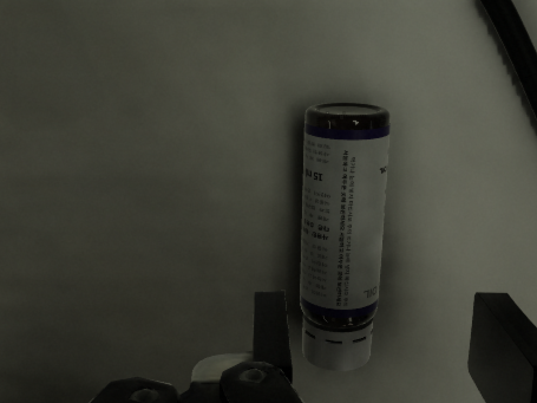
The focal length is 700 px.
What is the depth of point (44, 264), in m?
0.222
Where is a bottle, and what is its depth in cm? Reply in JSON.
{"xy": [353, 270], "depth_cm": 19.8}
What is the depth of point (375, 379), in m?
0.238
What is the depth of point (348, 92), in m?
0.205
